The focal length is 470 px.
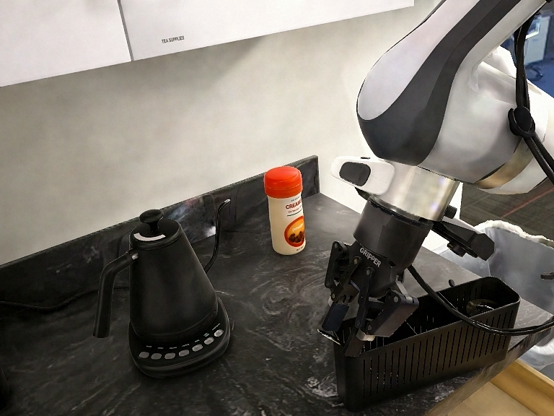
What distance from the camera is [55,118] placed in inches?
32.15

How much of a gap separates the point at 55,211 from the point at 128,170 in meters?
0.153

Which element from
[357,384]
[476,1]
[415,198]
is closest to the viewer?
[476,1]

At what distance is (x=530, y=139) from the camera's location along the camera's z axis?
35.7 centimetres

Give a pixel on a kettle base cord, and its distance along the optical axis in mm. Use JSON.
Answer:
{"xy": [45, 309], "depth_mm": 873}

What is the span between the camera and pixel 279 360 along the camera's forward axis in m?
0.720

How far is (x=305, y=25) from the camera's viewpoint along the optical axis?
0.657 metres

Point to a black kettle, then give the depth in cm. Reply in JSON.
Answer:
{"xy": [176, 272], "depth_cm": 70.1}

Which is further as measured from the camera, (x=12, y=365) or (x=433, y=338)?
(x=12, y=365)

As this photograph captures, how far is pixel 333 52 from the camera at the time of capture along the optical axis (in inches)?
43.08

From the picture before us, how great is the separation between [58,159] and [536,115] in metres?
0.760

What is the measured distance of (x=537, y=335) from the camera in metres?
0.742

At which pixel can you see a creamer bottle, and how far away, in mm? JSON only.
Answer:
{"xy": [280, 212], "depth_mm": 921}

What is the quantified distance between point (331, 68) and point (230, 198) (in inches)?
15.21

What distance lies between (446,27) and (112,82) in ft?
2.204

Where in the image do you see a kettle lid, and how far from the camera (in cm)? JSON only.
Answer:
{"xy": [148, 237], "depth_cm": 69.1}

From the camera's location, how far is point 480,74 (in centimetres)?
35.4

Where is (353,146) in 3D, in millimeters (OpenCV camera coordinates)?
(202, -162, 1237)

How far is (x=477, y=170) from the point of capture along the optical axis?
383 mm

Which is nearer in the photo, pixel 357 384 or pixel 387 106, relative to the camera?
pixel 387 106

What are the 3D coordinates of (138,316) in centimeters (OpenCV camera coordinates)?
(-21.4, 16.7, 72.5)
